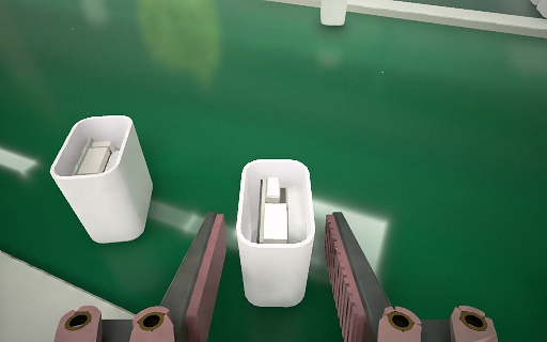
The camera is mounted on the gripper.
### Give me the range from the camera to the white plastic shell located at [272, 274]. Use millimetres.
123

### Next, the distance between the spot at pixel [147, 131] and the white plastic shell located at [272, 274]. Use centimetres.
15.5

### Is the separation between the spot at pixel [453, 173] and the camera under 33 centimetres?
yes

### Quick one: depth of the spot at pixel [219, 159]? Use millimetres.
213

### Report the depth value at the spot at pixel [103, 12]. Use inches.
16.2

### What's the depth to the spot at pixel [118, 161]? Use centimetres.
14.2

